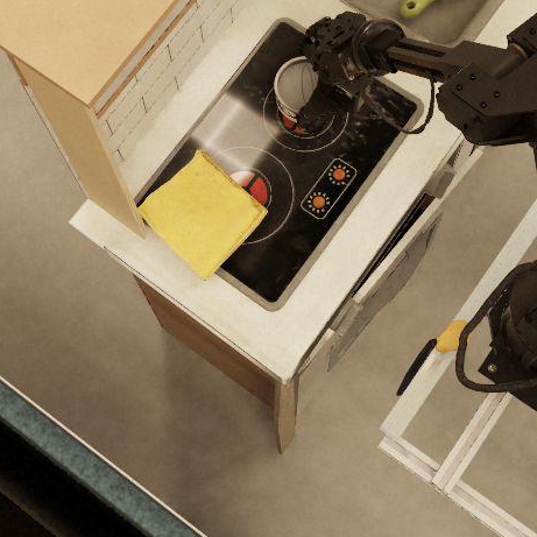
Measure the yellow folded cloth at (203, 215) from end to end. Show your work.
Real size ≈ 10.1 cm
Opposite edges: (167, 181), (237, 247)
Size in pixels = √((237 − 167)² + (247 − 181)²) = 96 px
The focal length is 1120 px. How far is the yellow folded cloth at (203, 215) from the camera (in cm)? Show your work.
Depth = focal length × real size / size in pixels = 1120 × 10.1 / 96 = 117.8 cm
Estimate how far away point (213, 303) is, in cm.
113.9
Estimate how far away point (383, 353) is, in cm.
179.3
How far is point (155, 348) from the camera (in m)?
1.814
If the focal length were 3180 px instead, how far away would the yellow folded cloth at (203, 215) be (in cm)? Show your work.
Depth = focal length × real size / size in pixels = 3180 × 10.1 / 96 = 334.6 cm
